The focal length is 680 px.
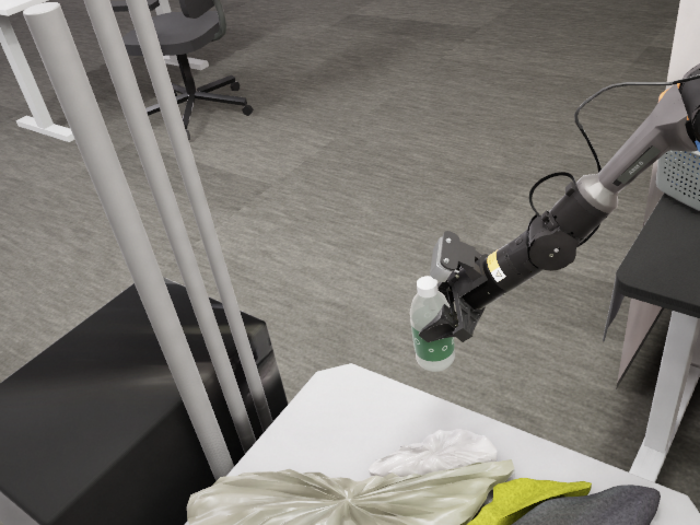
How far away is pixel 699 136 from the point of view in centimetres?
73.0

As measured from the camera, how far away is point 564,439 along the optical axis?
181.3cm

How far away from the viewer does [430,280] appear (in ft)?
3.269

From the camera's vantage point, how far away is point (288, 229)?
276.0 centimetres

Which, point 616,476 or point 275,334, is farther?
point 275,334

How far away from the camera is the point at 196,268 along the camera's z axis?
40.92 inches

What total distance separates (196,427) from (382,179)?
6.427 ft

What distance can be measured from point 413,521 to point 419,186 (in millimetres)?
2011

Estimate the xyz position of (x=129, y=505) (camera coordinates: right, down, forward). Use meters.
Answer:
(-0.373, 0.412, 1.158)

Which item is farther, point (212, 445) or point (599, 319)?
point (599, 319)

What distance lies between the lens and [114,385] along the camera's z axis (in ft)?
4.061

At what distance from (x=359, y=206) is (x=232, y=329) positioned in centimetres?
171.2

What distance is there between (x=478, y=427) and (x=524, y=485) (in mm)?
163

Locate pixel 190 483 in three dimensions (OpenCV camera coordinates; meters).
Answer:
(-0.297, 0.413, 1.276)

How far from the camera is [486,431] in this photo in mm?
1186

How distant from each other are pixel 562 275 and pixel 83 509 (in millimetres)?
1732

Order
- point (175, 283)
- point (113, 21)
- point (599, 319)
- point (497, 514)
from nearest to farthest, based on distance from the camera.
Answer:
point (113, 21), point (497, 514), point (175, 283), point (599, 319)

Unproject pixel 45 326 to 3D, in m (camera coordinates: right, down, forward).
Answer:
(-1.096, 0.230, 2.463)

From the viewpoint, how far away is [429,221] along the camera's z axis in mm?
2678

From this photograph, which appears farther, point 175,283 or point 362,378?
point 175,283

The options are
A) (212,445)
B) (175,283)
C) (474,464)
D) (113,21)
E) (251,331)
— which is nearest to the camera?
(113,21)

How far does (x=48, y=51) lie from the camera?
76.0 centimetres

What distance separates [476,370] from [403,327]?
29.6 cm
